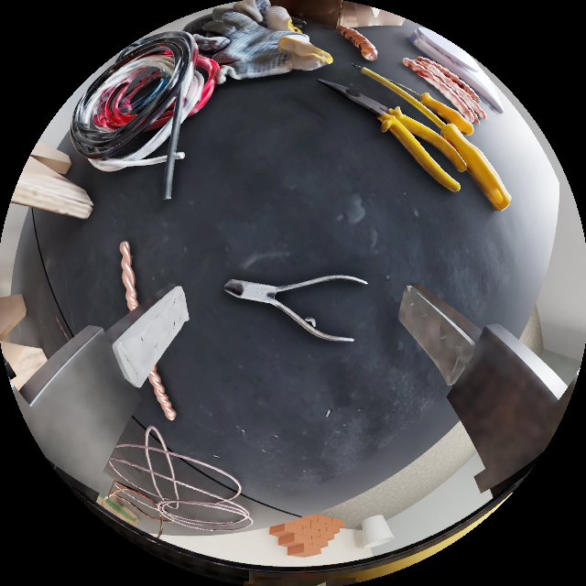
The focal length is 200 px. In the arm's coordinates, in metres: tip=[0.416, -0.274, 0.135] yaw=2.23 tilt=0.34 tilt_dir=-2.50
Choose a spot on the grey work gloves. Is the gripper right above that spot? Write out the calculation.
Grey work gloves: pixel (299, 60)
Going straight down, the gripper lands at: (292, 290)
Gap right in the image ≈ 0.009 m
Gap up in the image ≈ 0.240 m
Image right, in the arm's axes = (cos(yaw), sin(yaw)) = (cos(2.23), sin(2.23)) = (-0.612, 0.790)
Image up, in the arm's axes = (-sin(yaw), cos(yaw)) = (-0.790, -0.612)
Move = gap right * image right + gap up * image up = 0.009 * (-0.612, 0.790) + 0.240 * (-0.790, -0.612) = (-0.195, -0.140) m
New position = tip + move = (0.416, -0.274) + (-0.195, -0.140) = (0.221, -0.414) m
Distance to move = sqrt((-0.195)^2 + (-0.140)^2) = 0.240 m
Lined up (within 0.02 m)? 0.240 >= 0.02, so no
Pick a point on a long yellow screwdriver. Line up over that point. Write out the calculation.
Long yellow screwdriver: pixel (487, 174)
Going straight down, the gripper lands at: (292, 290)
Gap right in the image ≈ 0.203 m
Gap up in the image ≈ 0.122 m
Image right, in the arm's axes = (cos(yaw), sin(yaw)) = (cos(2.23), sin(2.23)) = (-0.612, 0.790)
Image up, in the arm's axes = (-sin(yaw), cos(yaw)) = (-0.790, -0.612)
Move = gap right * image right + gap up * image up = 0.203 * (-0.612, 0.790) + 0.122 * (-0.790, -0.612) = (-0.221, 0.086) m
New position = tip + move = (0.416, -0.274) + (-0.221, 0.086) = (0.195, -0.188) m
Distance to move = sqrt((-0.221)^2 + 0.086^2) = 0.237 m
Lined up already (within 0.02 m)? 0.237 >= 0.02, so no
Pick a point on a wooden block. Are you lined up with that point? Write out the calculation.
Wooden block: pixel (82, 204)
Going straight down, the gripper lands at: (292, 290)
Gap right in the image ≈ -0.227 m
Gap up in the image ≈ 0.097 m
Image right, in the arm's axes = (cos(yaw), sin(yaw)) = (cos(2.23), sin(2.23)) = (-0.612, 0.790)
Image up, in the arm's axes = (-sin(yaw), cos(yaw)) = (-0.790, -0.612)
Move = gap right * image right + gap up * image up = -0.227 * (-0.612, 0.790) + 0.097 * (-0.790, -0.612) = (0.062, -0.239) m
New position = tip + move = (0.416, -0.274) + (0.062, -0.239) = (0.478, -0.513) m
Distance to move = sqrt(0.062^2 + (-0.239)^2) = 0.247 m
Lined up (within 0.02 m)? 0.247 >= 0.02, so no
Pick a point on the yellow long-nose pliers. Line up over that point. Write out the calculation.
Yellow long-nose pliers: pixel (398, 120)
Going straight down, the gripper lands at: (292, 290)
Gap right in the image ≈ 0.103 m
Gap up in the image ≈ 0.163 m
Image right, in the arm's axes = (cos(yaw), sin(yaw)) = (cos(2.23), sin(2.23)) = (-0.612, 0.790)
Image up, in the arm's axes = (-sin(yaw), cos(yaw)) = (-0.790, -0.612)
Move = gap right * image right + gap up * image up = 0.103 * (-0.612, 0.790) + 0.163 * (-0.790, -0.612) = (-0.192, -0.018) m
New position = tip + move = (0.416, -0.274) + (-0.192, -0.018) = (0.224, -0.292) m
Distance to move = sqrt((-0.192)^2 + (-0.018)^2) = 0.193 m
Lined up already (within 0.02 m)? 0.193 >= 0.02, so no
